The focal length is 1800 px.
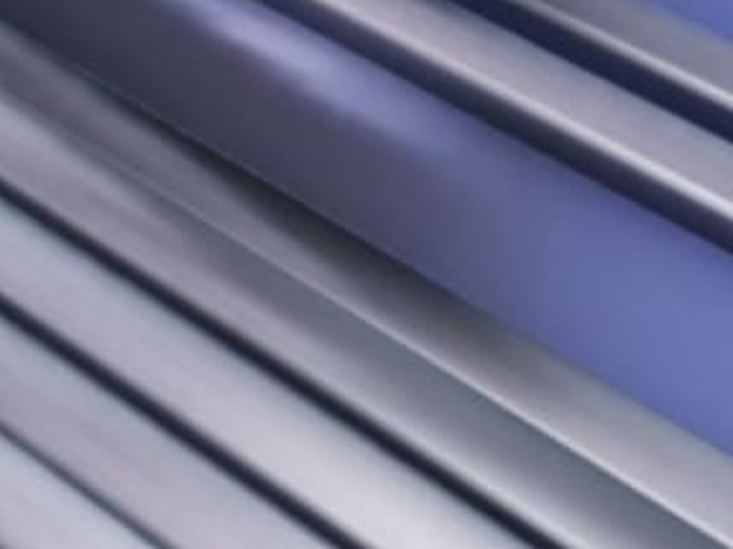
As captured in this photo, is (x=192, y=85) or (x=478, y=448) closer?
(x=478, y=448)

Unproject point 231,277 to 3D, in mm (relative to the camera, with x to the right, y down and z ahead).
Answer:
(-11, 0, 146)

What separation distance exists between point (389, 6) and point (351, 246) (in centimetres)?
3.3

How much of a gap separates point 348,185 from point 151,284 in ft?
0.078

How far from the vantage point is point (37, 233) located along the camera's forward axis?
0.148 metres

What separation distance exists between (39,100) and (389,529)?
54 millimetres

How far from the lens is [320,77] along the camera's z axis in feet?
0.562

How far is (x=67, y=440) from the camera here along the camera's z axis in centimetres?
13.3

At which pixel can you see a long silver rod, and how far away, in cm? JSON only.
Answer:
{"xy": [282, 233], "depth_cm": 15.0}

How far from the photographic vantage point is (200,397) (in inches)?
5.41

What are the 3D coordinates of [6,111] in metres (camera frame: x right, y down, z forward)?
(-0.032, -0.015, 0.158)

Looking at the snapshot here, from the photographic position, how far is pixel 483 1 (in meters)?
0.178

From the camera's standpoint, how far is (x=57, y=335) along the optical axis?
141 millimetres

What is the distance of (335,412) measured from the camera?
0.460 feet

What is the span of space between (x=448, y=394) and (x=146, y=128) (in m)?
0.038

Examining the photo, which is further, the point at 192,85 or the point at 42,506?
the point at 192,85

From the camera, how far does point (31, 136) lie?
156 mm
